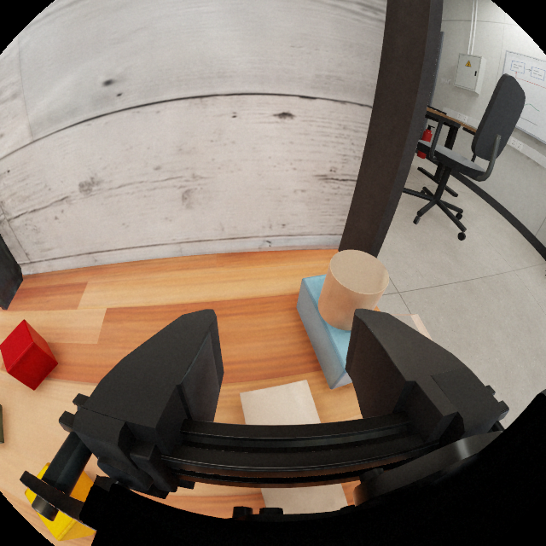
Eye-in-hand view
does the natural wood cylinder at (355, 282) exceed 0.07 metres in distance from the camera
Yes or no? yes
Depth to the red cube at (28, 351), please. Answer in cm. 9 centimetres
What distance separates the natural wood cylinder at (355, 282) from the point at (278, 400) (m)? 0.06 metres
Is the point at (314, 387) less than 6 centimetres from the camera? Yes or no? no
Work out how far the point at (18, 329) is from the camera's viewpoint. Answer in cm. 9 centimetres
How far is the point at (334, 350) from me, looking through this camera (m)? 0.11 metres
